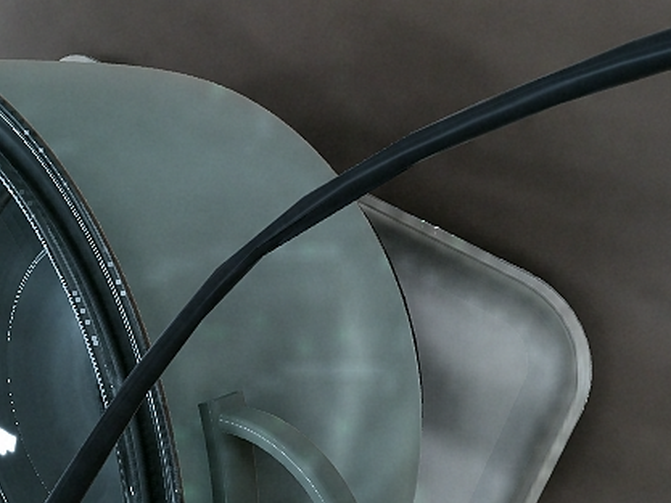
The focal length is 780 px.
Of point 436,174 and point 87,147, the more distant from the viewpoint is point 436,174.
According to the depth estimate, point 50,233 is 17.7 cm from the camera.
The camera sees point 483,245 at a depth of 29.0 cm.
